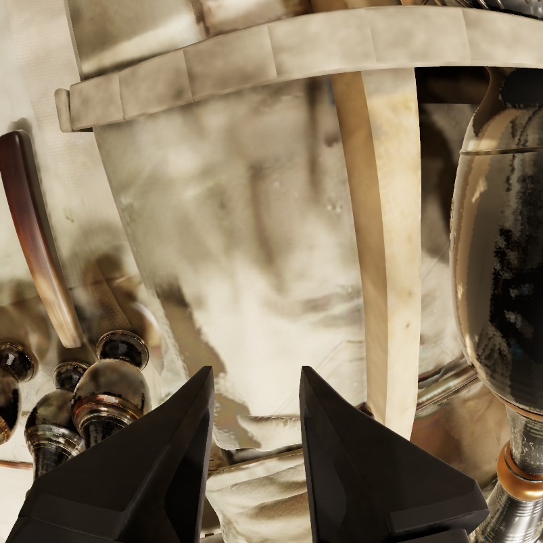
Tell me the distance between the camera and the flat strap at (207, 76). I need it in mm.
78
What's the 3D distance the curved brown bar at (18, 196) to the flat strap at (207, 76)? I need it in mm.
341
Please tell me the depth of the curved brown bar at (18, 196) as seen from the camera. I need it in mm.
293
